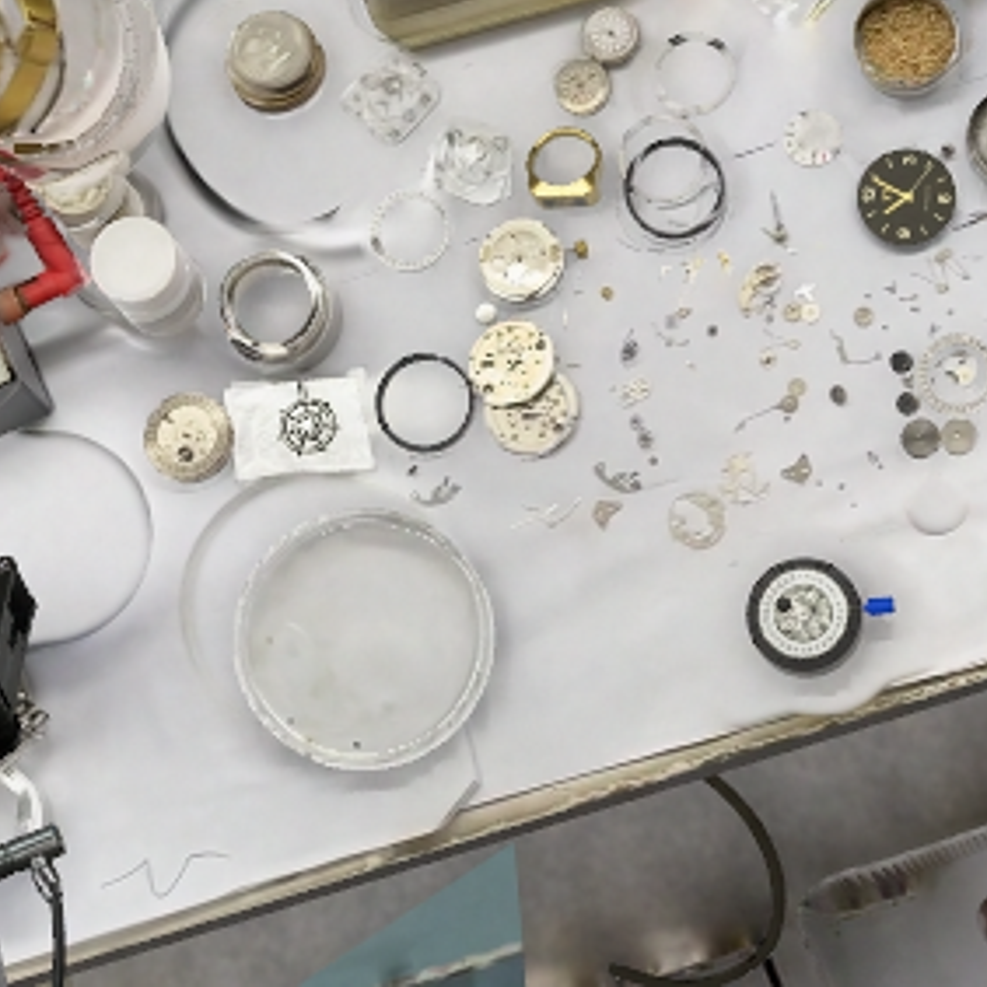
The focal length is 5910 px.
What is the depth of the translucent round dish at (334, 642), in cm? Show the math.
Real size ≈ 7.6 cm
Edge pixels: (270, 730), (454, 546)
Size in the image = √((454 - 270)² + (730 - 546)²) = 260 px
Depth = focal length × real size / size in the image = 5910 × 7.6 / 260 = 172.8 cm
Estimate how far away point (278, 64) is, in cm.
177.6
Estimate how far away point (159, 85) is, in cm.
172.2
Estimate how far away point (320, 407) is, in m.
1.756
